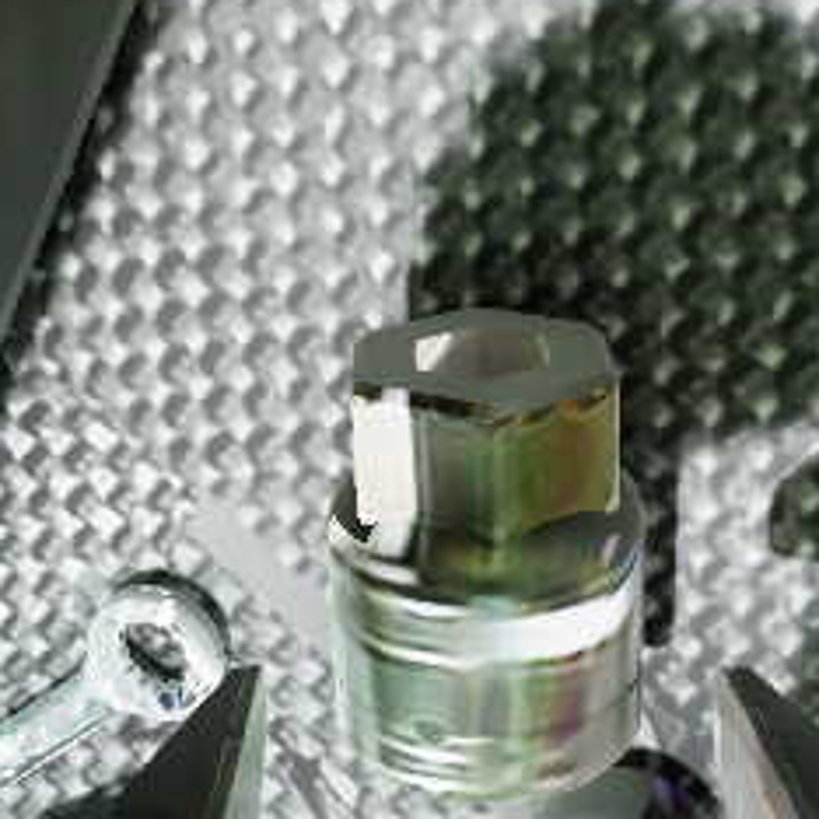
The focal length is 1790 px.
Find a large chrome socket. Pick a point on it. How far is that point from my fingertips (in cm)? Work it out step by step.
Where the fingertips would meet: at (489, 694), depth ≈ 15.6 cm
Large chrome socket: at (453, 411), depth ≈ 15.2 cm
Forward = object depth - fingertip depth = 15.2 - 15.6 = -0.4 cm
Right of the fingertips ≈ -0.3 cm
Down from the fingertips ≈ -2.5 cm
Straight-line distance = sqrt(forward^2 + right^2 + down^2) = sqrt((-0.4)^2 + (-0.3)^2 + (-2.5)^2) = 2.5 cm
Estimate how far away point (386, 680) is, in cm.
16.3
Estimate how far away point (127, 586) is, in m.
0.208
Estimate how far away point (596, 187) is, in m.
0.169
